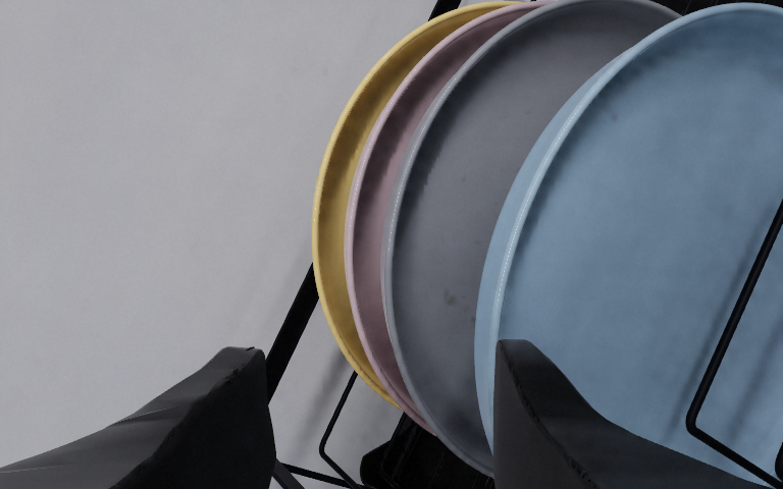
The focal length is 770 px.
depth reading for the spot at pixel (343, 340) = 30.2 centimetres
wrist cam up-down from the gripper's centerline to the spot at pixel (355, 178) = 0.4 centimetres up
sideways alignment to the spot at pixel (614, 294) = 7.0 centimetres right
the spot at pixel (343, 340) side relative to gripper (left/right) = Left
the spot at pixel (355, 178) horizontal side vs hand = Left
